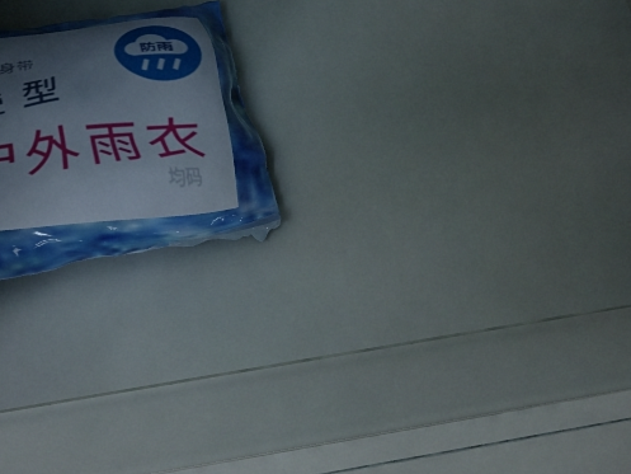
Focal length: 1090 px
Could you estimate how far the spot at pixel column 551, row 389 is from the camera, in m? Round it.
Approximately 0.31 m.
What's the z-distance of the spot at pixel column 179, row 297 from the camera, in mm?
Approximately 317 mm.
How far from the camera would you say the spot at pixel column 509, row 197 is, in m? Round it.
Approximately 0.34 m.
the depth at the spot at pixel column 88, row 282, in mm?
Approximately 318 mm.
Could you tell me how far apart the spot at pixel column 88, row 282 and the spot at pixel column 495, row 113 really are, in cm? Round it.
Approximately 14 cm.
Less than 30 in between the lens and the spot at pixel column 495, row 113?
Yes.
